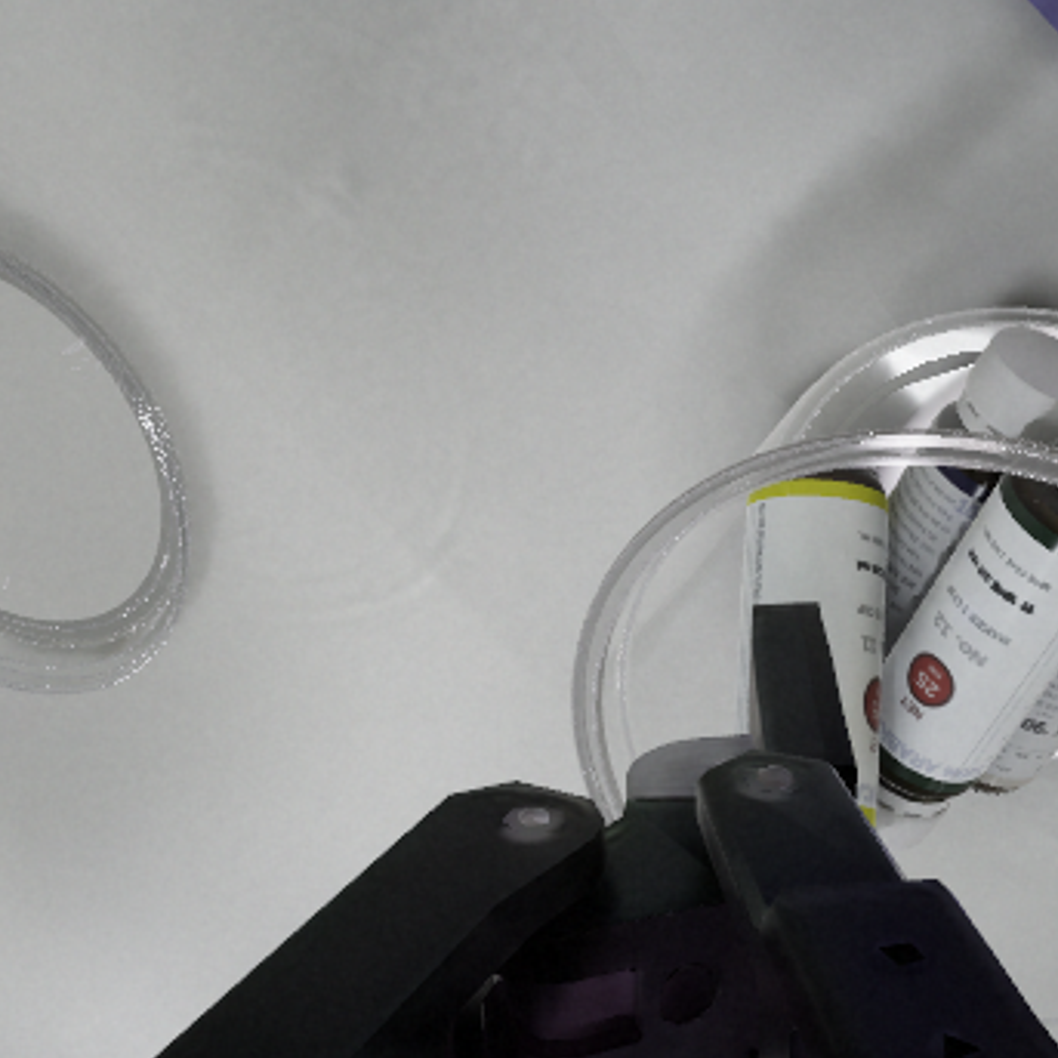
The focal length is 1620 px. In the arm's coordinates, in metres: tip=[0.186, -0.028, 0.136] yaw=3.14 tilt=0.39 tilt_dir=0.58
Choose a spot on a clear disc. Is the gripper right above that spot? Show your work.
Clear disc: pixel (75, 575)
Where the gripper would land: (1041, 454)
Gap right in the image ≈ -0.223 m
Gap up in the image ≈ -0.101 m
Image right, in the arm's axes = (cos(yaw), sin(yaw)) = (cos(3.14), sin(3.14)) = (-1.000, 0.002)
Image up, in the arm's axes = (-sin(yaw), cos(yaw)) = (-0.002, -1.000)
Move = gap right × image right + gap up × image up = -0.223 × (-1.000, 0.002) + (-0.101) × (-0.002, -1.000) = (0.223, 0.101) m
New position = tip + move = (0.186, -0.028) + (0.223, 0.101) = (0.409, 0.073) m
Length of the move = √(0.223² + 0.101²) = 0.245 m
Lined up (within 0.02 m)? 0.245 ≥ 0.02, so no
